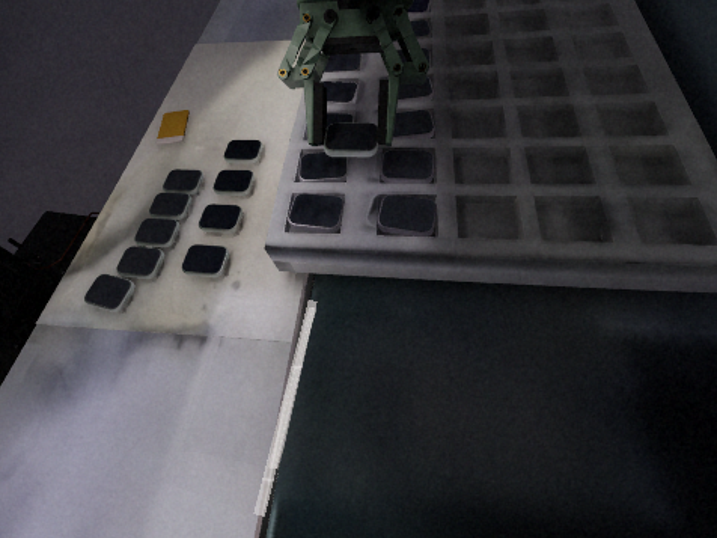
### From the camera, how far is the black-topped rounded block at (x=152, y=234)? (in meters)
0.411

### From the camera, how far is the dark-topped rounded block at (x=422, y=127)? (in meters)
0.372

### From the camera, how far is the spot at pixel (x=187, y=235)? (in meters)
0.424

